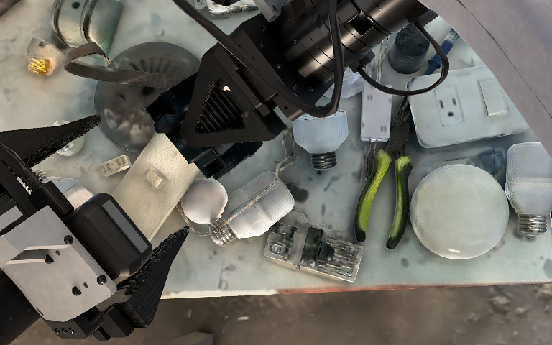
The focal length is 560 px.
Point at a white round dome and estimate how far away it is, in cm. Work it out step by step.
Location: (452, 227)
Edge pixels: (409, 211), (508, 211)
Size in the image = 508 - 409 = 99 px
Real size ≈ 9.0 cm
Distance from the camera = focal length * real size / size in the image = 560 * 9.0 / 99 = 50.9 cm
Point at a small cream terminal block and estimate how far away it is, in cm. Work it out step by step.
Location: (108, 166)
Edge pixels: (101, 171), (130, 159)
Size in the image = sqrt((130 - 101)^2 + (171 - 159)^2) = 31 px
Real size ≈ 3.1 cm
Distance from the camera = focal length * real size / size in the image = 560 * 3.1 / 31 = 56.0 cm
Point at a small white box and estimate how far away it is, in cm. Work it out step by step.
Location: (372, 100)
Edge pixels: (360, 131), (390, 132)
Size in the image = sqrt((390 - 360)^2 + (132 - 131)^2) = 30 px
Real size ≈ 2.9 cm
Distance from the camera = focal length * real size / size in the image = 560 * 2.9 / 30 = 54.1 cm
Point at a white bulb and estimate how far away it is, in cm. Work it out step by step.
Location: (241, 223)
Edge pixels: (211, 237), (286, 187)
Size in the image = sqrt((286 - 211)^2 + (237 - 187)^2) = 90 px
Real size ≈ 8.6 cm
Distance from the camera = focal length * real size / size in the image = 560 * 8.6 / 90 = 53.5 cm
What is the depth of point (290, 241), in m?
0.556
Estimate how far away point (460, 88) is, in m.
0.561
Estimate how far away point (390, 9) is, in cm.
31.7
